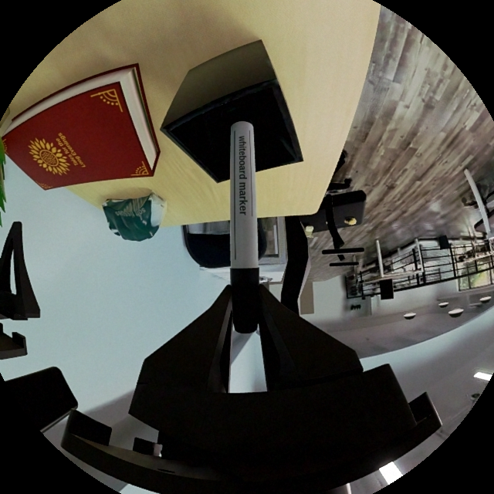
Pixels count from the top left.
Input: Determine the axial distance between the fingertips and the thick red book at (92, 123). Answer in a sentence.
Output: Only counting the approach direction, the thick red book is forward of the fingertip plane by 4.3 in.
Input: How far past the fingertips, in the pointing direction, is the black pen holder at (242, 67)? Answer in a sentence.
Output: The approach depth from the fingertips to the black pen holder is about 2.4 in.
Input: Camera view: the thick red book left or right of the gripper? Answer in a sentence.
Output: For alignment with the thick red book, the direction of travel is left.
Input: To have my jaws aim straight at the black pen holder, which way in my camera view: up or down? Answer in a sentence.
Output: Going by the hand-eye camera, the hand must shift toward the black pen holder up.
